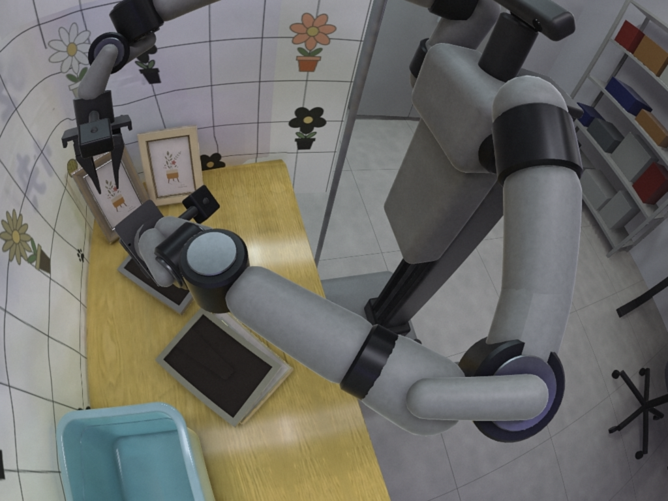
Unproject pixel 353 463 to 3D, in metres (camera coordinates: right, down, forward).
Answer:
(0.037, 0.395, 0.543)

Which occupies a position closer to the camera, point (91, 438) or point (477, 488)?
point (91, 438)

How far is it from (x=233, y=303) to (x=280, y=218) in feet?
1.831

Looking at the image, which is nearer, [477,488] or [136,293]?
[136,293]

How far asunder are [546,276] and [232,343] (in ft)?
1.755

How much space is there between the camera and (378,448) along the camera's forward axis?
1204 mm

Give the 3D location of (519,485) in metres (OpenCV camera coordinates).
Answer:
(0.865, 1.096, 1.148)

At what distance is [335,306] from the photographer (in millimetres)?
276

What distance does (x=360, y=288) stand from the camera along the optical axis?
1362 millimetres

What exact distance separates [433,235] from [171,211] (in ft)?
2.018

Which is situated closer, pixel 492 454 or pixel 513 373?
pixel 513 373

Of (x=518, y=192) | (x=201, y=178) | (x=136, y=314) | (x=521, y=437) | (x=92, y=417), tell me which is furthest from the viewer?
(x=201, y=178)

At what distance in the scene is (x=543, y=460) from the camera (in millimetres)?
1223

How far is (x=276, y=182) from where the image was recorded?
881 mm

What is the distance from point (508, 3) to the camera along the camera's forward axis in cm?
31.3

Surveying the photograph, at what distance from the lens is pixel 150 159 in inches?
27.66

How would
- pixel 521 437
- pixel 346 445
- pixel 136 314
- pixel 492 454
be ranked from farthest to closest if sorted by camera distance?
pixel 492 454
pixel 136 314
pixel 346 445
pixel 521 437

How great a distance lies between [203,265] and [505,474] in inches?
64.02

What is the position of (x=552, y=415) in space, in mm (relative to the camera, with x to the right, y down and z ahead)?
(179, 135, 214)

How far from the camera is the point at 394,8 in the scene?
1631mm

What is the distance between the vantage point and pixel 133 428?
17.35 inches

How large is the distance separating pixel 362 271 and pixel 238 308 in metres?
1.396

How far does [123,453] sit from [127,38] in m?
0.677
